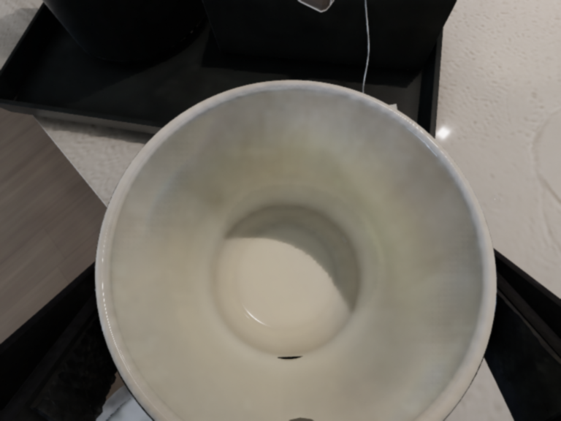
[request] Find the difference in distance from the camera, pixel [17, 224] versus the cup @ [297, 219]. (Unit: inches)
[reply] Close to 40.2 inches.
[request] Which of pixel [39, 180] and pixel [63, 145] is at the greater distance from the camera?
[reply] It's pixel [39, 180].
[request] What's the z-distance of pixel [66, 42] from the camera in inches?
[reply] It's roughly 10.0 inches from the lens.
